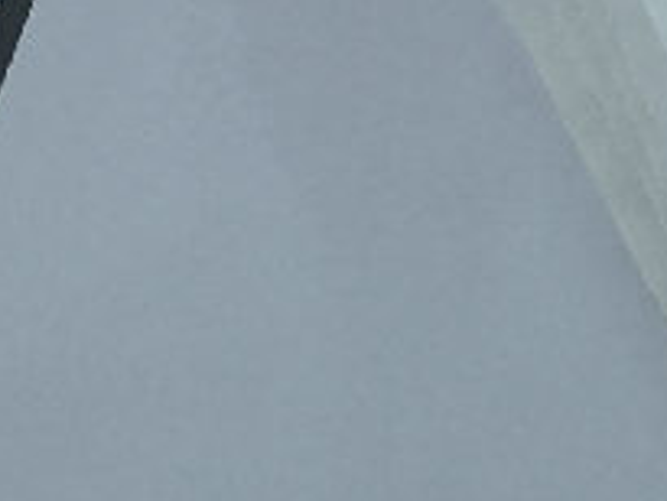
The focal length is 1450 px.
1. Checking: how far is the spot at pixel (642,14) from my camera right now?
Around 211 mm.
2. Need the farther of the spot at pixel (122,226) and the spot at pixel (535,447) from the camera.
The spot at pixel (122,226).
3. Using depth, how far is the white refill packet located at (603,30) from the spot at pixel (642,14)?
Around 6 mm.
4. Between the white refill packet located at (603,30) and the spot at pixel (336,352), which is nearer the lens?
The spot at pixel (336,352).
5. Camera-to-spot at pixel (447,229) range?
Around 186 mm.
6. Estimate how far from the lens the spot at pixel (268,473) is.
Around 152 mm.
